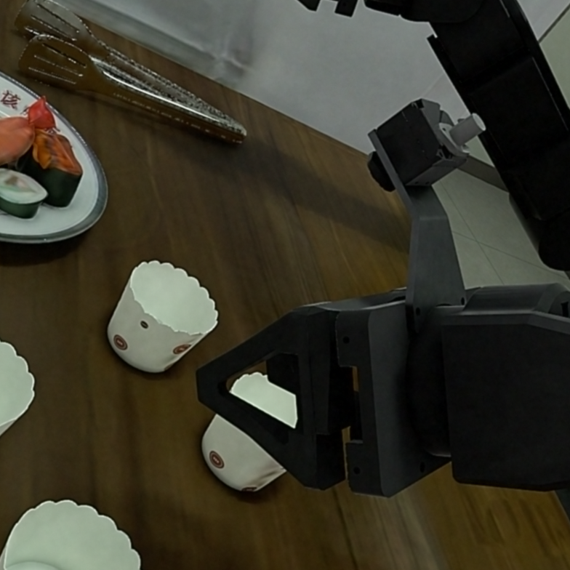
[request] Is the white paper cup near <47, 558> or is the sushi roll near <28, 199> the farther one from the camera?
[reply] the sushi roll
[request] Is the surface at <370, 278> or is the surface at <183, 225> the farther one from the camera?
[reply] the surface at <370, 278>
[request] Is the surface at <347, 501> or is the surface at <544, 86> the farther one from the camera?
[reply] the surface at <544, 86>
[request] Is the surface at <534, 174> or is the surface at <0, 486> the farther one from the camera?
[reply] the surface at <534, 174>
[request] Range to the surface at <532, 235>? A rough figure will do.
[reply] 88 centimetres
[request] Roughly how far is the white paper cup near <47, 558> from the sushi roll near <28, 199> in the actual scene? A rough figure will do.
[reply] 24 centimetres
